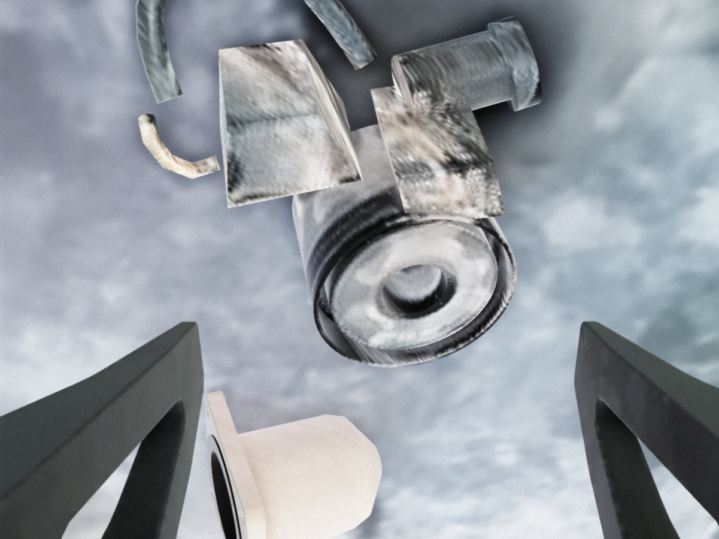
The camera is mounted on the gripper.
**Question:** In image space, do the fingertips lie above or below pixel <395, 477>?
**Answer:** Above.

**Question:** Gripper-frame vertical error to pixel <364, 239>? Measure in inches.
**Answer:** up: 0.6

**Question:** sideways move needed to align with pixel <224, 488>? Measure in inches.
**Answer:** left: 1.8

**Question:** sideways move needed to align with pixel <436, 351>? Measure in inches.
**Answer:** right: 0.4

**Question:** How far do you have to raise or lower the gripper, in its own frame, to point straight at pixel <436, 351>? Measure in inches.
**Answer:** down: 0.8

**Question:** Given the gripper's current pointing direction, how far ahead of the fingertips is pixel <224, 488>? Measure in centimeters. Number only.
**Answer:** 4.7

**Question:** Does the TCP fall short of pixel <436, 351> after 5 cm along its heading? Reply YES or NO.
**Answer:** NO.

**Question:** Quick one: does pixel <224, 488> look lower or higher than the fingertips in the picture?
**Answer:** Lower.

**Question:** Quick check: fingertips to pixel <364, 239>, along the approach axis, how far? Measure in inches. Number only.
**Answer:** 0.6

